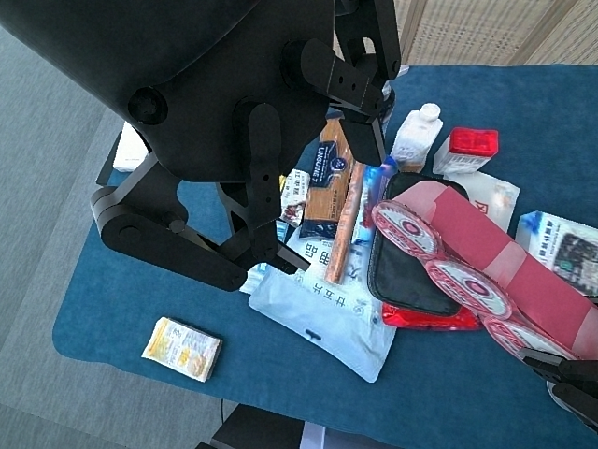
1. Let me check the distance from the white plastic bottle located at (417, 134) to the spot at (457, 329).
Approximately 312 millimeters.
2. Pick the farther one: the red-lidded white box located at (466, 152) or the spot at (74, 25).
The red-lidded white box located at (466, 152).
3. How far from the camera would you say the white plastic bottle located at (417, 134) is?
Approximately 366 millimeters.
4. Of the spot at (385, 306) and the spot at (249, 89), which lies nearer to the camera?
The spot at (249, 89).
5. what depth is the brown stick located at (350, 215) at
Approximately 394 millimeters.
